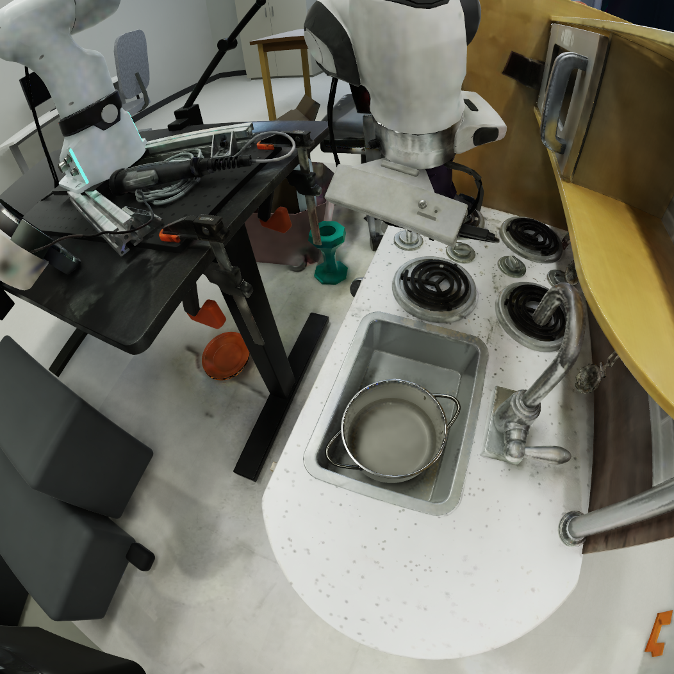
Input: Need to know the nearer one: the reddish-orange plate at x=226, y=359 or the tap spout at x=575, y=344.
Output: The tap spout
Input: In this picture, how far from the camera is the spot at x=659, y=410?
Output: ~8.4 inches
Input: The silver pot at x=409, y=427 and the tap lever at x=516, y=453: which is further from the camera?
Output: The silver pot
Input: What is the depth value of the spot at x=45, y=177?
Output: ~29.1 inches
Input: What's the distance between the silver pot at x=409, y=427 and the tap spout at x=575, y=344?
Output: ~10.6 inches
